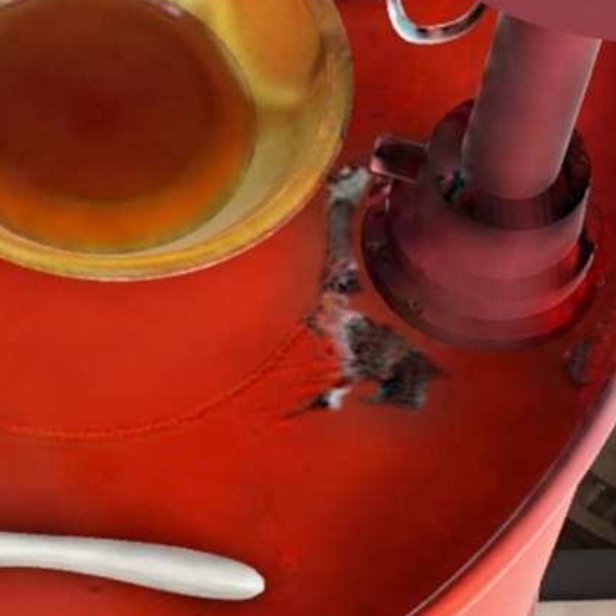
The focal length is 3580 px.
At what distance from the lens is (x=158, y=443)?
1.076 metres

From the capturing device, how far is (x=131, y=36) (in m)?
1.140

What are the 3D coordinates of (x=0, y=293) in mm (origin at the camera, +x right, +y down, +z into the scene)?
(-94, -5, 1098)

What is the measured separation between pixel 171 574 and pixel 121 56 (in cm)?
18.5

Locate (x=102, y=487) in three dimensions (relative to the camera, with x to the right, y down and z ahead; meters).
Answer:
(-0.061, 0.053, 1.066)

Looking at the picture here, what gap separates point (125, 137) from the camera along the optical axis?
112.0 centimetres

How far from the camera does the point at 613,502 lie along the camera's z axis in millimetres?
2166

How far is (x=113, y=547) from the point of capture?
1.041 metres

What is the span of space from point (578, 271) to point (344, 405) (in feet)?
0.273

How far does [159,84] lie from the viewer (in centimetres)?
113.2

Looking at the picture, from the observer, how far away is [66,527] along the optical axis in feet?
3.470

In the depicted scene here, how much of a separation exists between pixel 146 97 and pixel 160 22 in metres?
0.030

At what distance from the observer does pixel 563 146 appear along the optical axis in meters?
1.066

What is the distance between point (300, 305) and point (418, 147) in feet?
0.200

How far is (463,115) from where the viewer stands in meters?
1.093

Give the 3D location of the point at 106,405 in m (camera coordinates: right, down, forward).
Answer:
(-0.061, 0.029, 1.081)
